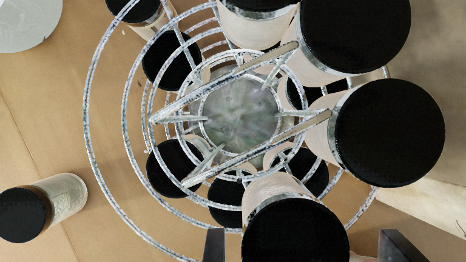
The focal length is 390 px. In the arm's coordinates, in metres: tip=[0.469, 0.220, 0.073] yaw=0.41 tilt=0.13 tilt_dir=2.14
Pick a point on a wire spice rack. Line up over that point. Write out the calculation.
Wire spice rack: pixel (236, 133)
Going straight down, the gripper lands at: (295, 239)
Gap right in the picture ≈ -0.028 m
Gap up in the picture ≈ 0.037 m
Picture right, in the arm's axes = (cos(yaw), sin(yaw)) = (cos(0.41), sin(0.41)) = (0.917, 0.399)
Picture up, in the arm's axes = (-sin(yaw), cos(yaw)) = (-0.399, 0.917)
Move = gap right × picture right + gap up × picture up = -0.028 × (0.917, 0.399) + 0.037 × (-0.399, 0.917) = (-0.040, 0.023) m
New position = tip + move = (0.469, 0.220) + (-0.040, 0.023) = (0.429, 0.243) m
Distance to move = √((-0.040)² + 0.023²) = 0.046 m
Lined up already (within 0.02 m)? 0.046 ≥ 0.02, so no
